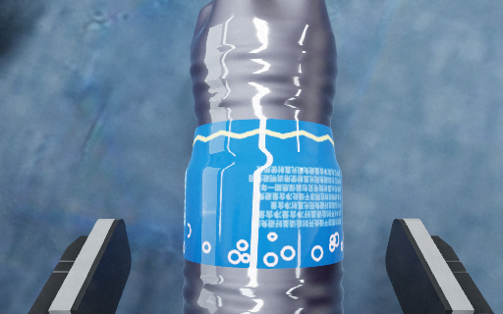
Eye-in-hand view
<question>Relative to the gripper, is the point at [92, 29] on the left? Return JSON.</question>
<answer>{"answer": true}</answer>
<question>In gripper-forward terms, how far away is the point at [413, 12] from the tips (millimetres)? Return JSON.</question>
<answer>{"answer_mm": 81}</answer>
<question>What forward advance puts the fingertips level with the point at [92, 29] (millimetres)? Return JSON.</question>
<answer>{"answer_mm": 77}</answer>
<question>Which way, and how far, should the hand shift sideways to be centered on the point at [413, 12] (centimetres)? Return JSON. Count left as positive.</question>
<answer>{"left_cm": -7}</answer>
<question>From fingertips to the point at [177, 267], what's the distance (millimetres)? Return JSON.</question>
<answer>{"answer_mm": 52}</answer>
